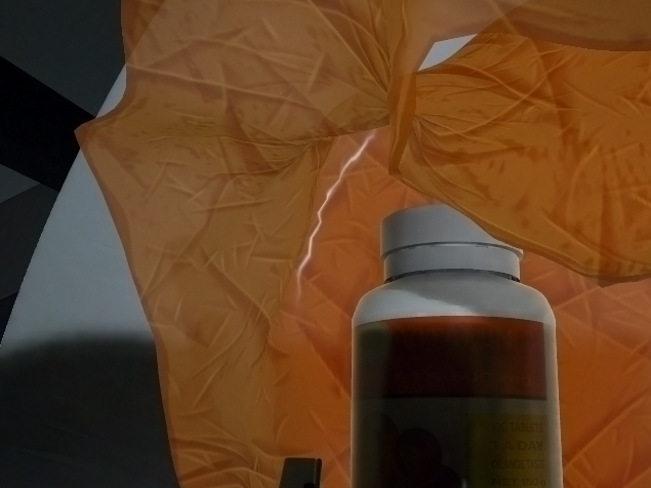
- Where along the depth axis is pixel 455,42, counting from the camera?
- 10.6 inches
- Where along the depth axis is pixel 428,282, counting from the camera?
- 7.8 inches
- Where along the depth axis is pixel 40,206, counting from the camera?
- 67.4 inches
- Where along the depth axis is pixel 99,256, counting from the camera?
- 11.9 inches
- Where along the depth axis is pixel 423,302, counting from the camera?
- 7.7 inches
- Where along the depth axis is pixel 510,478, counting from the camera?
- 7.2 inches
